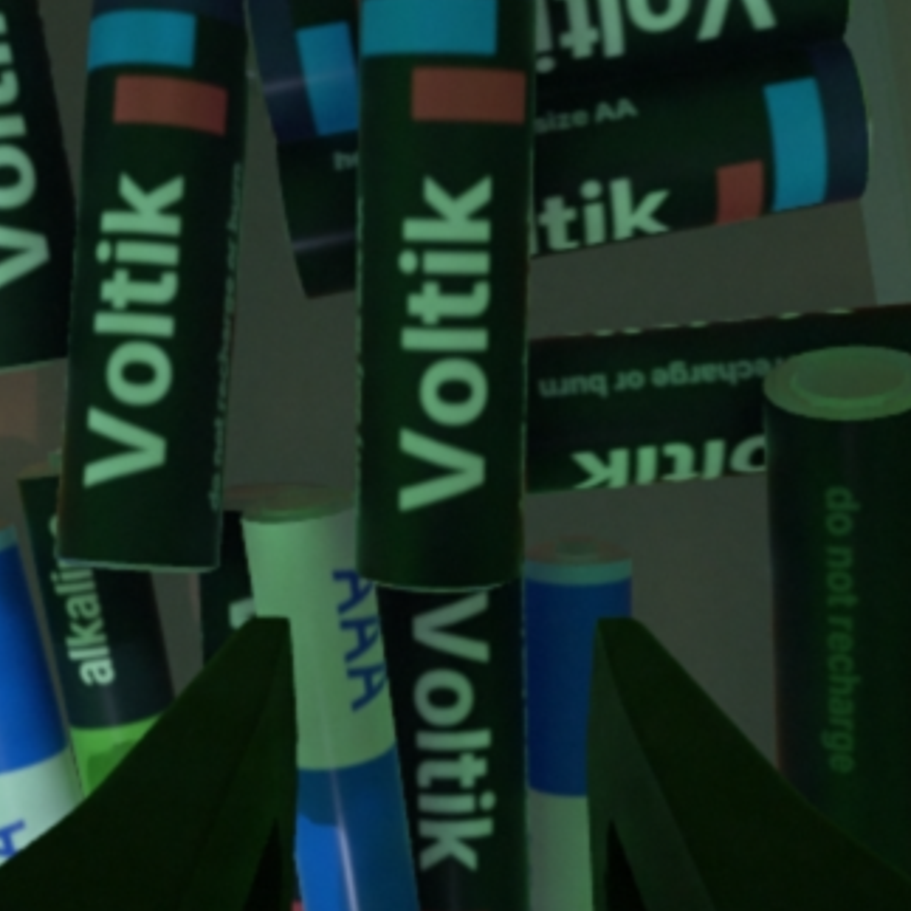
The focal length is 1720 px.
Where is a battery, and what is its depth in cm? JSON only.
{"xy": [449, 162], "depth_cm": 13.0}
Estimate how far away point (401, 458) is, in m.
0.135
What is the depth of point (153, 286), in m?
0.141
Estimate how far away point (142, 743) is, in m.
0.097
